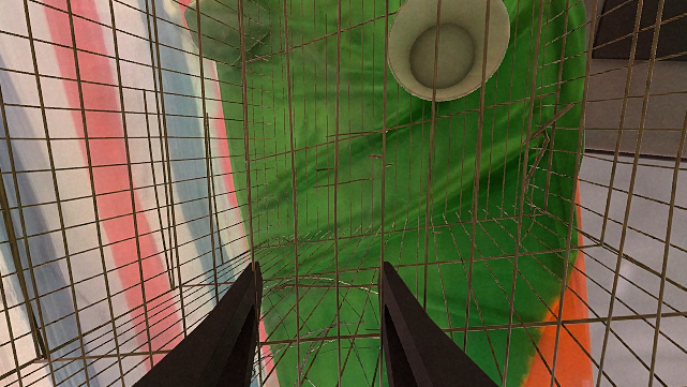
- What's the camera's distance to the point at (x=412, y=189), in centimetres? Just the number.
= 42.3
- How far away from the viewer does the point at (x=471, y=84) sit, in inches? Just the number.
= 10.0
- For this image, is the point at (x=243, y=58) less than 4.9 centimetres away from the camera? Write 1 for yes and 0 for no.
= 0
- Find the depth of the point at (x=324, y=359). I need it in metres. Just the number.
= 0.495
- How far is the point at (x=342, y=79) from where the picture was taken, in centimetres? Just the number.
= 42.1
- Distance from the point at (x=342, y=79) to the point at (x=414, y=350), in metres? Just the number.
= 0.393
